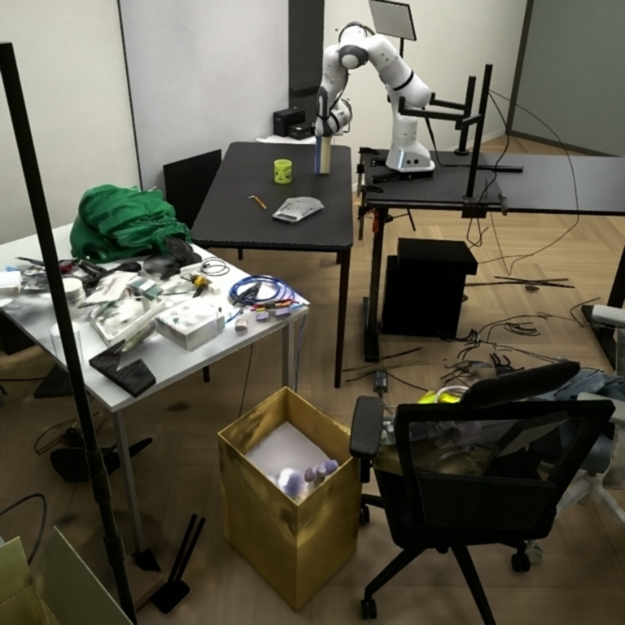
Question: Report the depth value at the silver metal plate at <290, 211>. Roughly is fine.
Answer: 3.0 metres

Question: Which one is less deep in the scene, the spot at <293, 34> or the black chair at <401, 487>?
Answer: the black chair at <401, 487>

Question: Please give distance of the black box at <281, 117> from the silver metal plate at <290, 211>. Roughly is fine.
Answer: 1.5 metres

